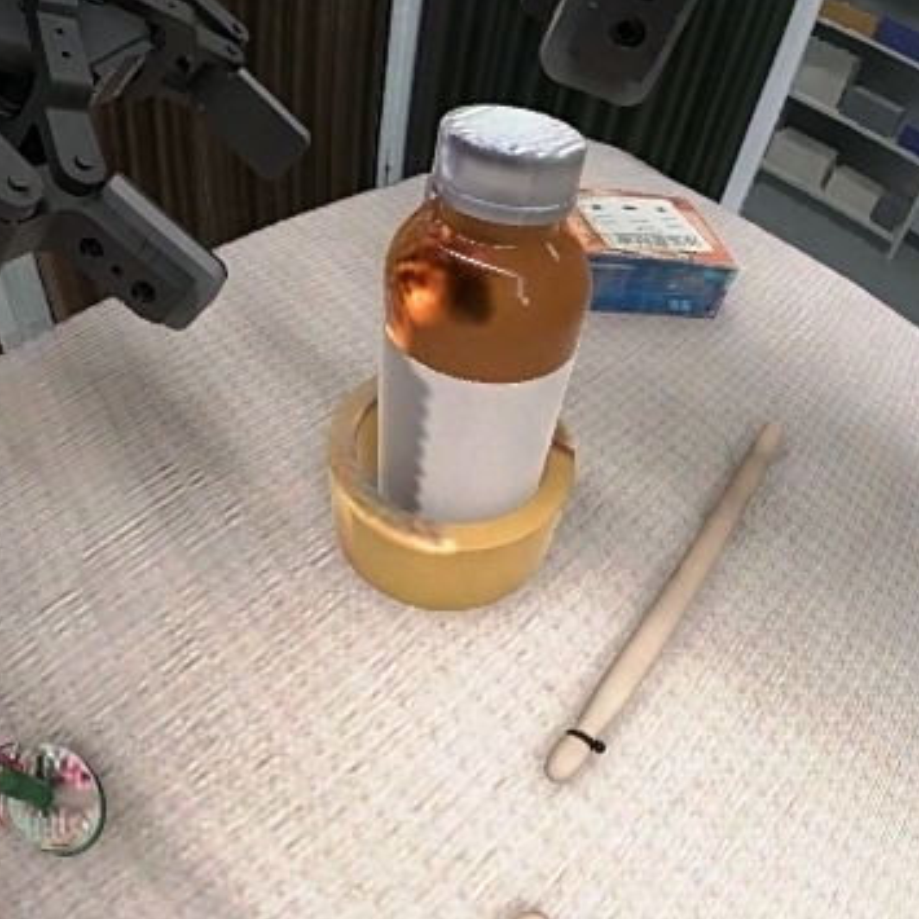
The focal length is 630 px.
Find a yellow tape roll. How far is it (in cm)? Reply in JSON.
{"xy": [412, 555], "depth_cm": 21.0}
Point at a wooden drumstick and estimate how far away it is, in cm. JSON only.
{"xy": [692, 578], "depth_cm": 25.9}
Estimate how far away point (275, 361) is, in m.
0.314
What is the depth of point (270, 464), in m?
0.270
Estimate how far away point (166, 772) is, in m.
0.168
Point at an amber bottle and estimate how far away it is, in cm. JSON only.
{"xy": [477, 291], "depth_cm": 15.7}
